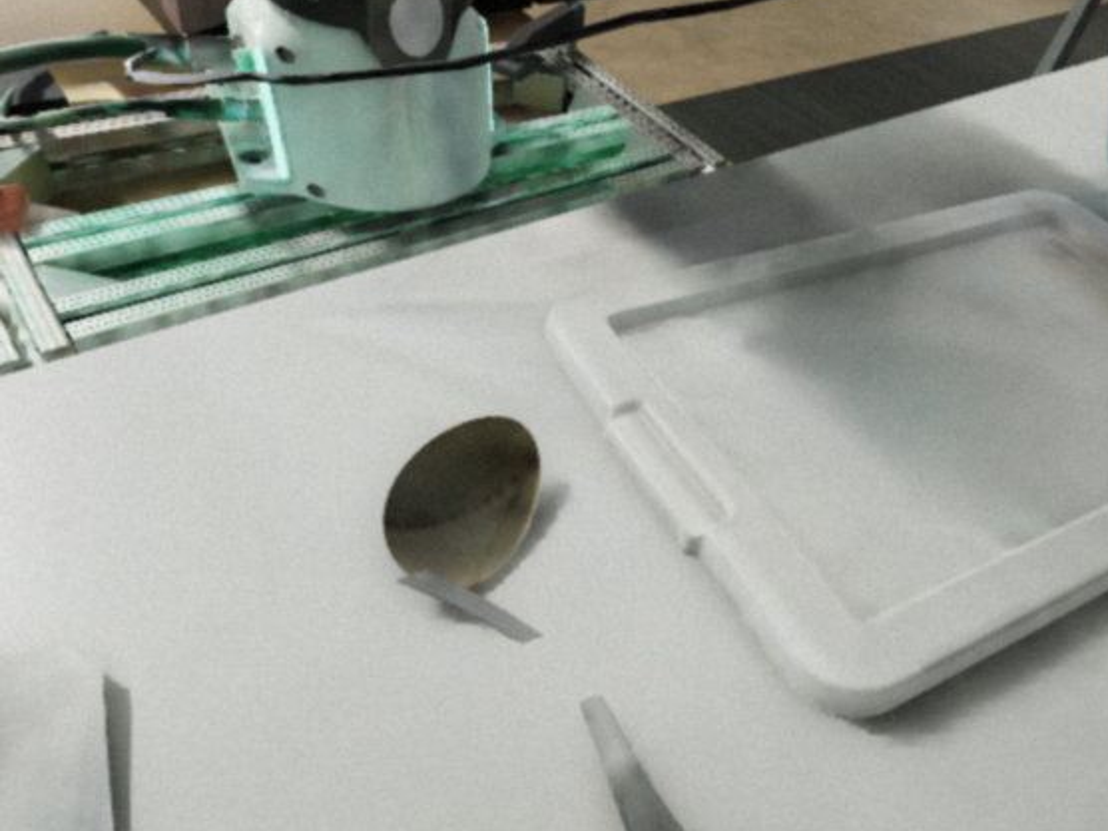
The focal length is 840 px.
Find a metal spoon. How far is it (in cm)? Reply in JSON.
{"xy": [463, 495], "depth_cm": 27.5}
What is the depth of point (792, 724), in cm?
24.6
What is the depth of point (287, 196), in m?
0.545
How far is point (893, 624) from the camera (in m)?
0.258
